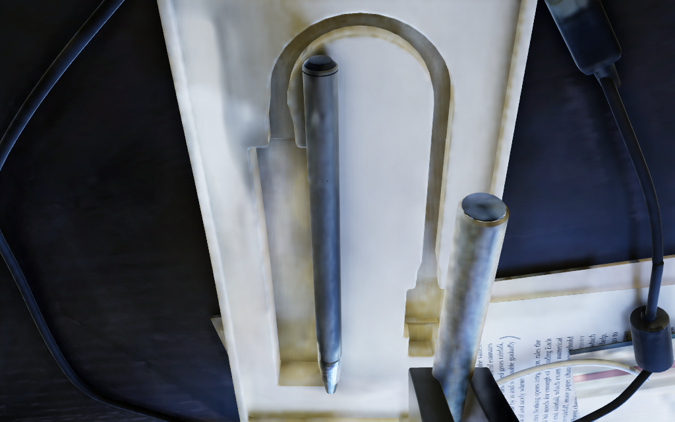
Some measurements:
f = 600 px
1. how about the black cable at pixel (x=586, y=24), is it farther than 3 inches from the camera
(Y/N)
Y.
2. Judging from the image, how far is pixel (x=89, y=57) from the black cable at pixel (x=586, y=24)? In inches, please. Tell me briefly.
Roughly 5 inches.
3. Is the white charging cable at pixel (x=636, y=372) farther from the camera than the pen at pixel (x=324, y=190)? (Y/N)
Y.
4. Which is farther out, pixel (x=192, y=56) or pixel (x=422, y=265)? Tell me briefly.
Pixel (x=422, y=265), by depth.
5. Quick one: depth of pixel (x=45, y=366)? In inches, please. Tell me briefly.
10 inches, roughly.
